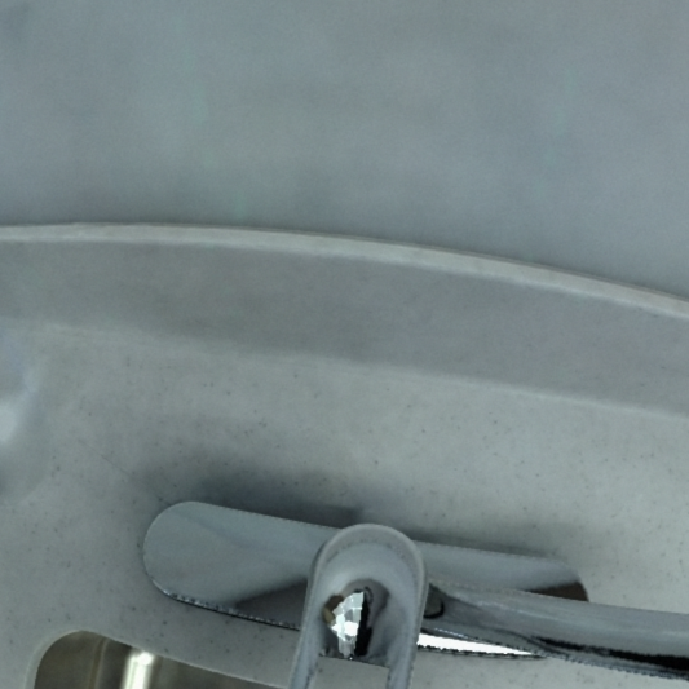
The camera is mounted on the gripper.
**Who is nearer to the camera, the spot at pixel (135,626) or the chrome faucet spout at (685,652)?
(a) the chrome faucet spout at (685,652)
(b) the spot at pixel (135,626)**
a

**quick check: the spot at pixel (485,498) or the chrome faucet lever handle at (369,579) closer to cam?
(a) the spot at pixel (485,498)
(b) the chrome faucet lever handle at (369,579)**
b

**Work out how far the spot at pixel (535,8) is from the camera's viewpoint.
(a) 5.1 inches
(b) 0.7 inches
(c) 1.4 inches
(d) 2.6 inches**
a

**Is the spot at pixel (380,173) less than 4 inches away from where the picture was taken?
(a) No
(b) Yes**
a

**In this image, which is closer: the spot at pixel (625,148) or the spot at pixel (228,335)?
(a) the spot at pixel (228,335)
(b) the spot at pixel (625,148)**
b

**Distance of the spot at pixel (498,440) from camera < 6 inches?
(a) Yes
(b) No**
b

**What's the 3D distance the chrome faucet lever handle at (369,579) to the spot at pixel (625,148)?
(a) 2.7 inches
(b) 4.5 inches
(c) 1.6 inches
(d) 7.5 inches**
d

